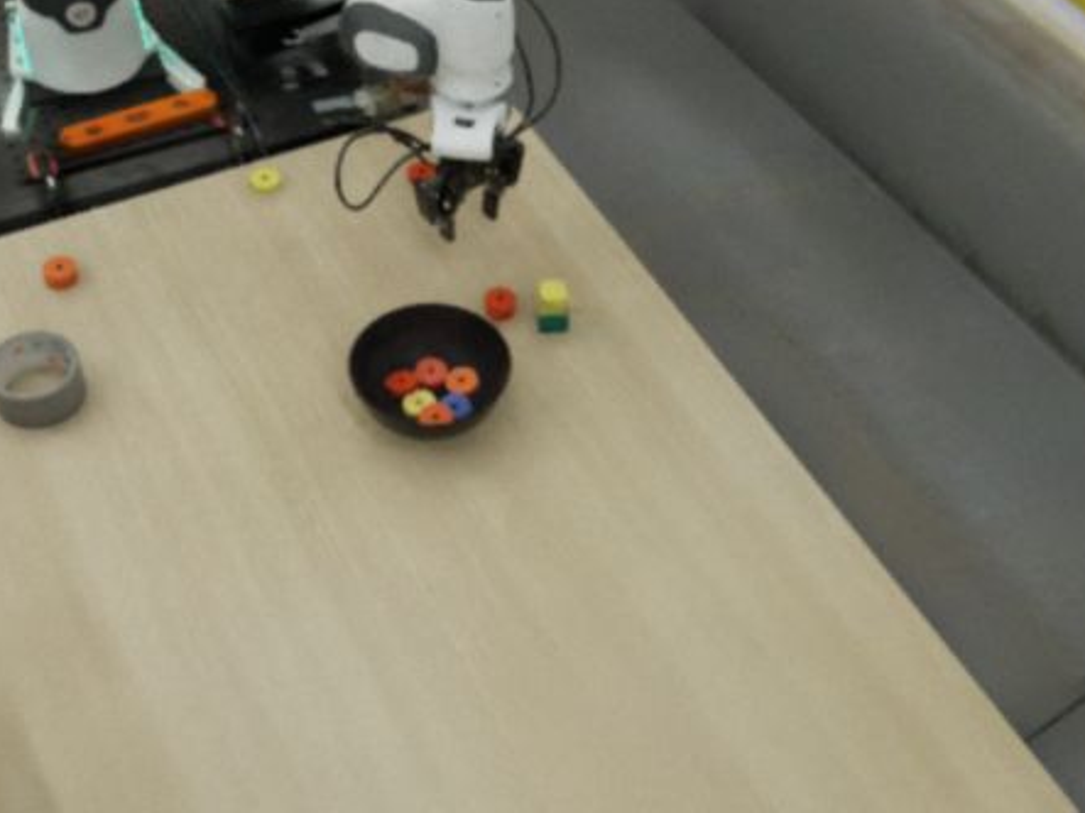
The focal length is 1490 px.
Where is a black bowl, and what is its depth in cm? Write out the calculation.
Location: (491, 361)
Edges: (347, 373), (508, 373)
Span in pixels = 508 − 347 = 161 px
Actual span ≈ 17.0 cm
Distance from the camera = focal length × actual span ÷ span in pixels = 1490 × 17.0 ÷ 161 = 157.3 cm
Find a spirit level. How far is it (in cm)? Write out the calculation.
Location: (111, 126)
Edges: (61, 144), (214, 99)
Span in pixels = √((214 − 61)² + (144 − 99)²) = 159 px
Actual span ≈ 19.3 cm
Distance from the camera = focal length × actual span ÷ span in pixels = 1490 × 19.3 ÷ 159 = 180.9 cm
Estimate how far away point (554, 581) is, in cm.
148.3
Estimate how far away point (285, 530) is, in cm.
149.2
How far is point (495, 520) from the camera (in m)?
1.525
